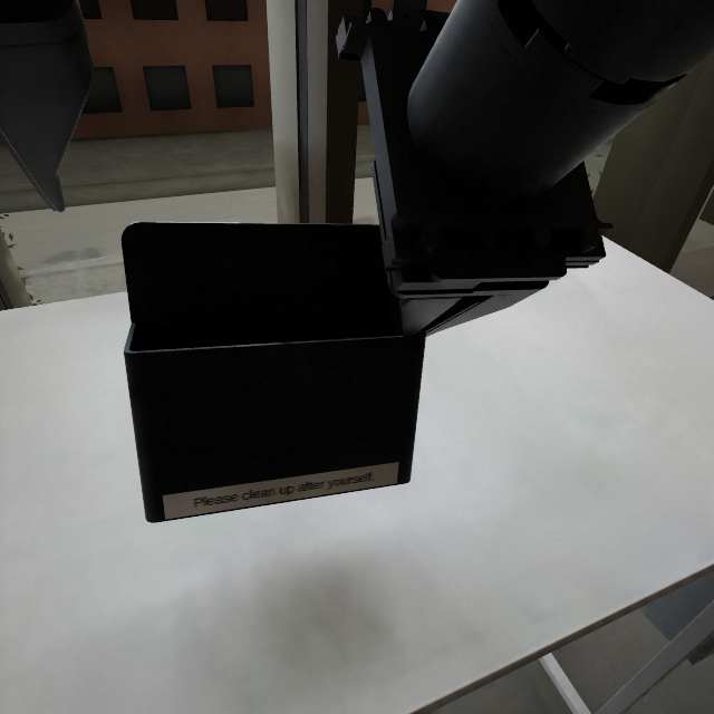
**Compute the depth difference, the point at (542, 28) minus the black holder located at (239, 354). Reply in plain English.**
Depth difference is -9.1cm.

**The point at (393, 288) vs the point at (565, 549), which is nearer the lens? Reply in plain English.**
The point at (393, 288), I think.

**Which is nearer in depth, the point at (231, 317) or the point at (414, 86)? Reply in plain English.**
The point at (414, 86), I think.

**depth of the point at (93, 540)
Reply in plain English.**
Close to 27.6cm.

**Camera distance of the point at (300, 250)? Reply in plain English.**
Around 22.8cm.

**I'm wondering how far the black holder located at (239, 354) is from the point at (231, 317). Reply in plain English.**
Best guess: 3.7cm.

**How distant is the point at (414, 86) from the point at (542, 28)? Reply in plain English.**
roughly 5.5cm

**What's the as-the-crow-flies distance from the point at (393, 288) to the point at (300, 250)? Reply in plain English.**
Just about 7.6cm.

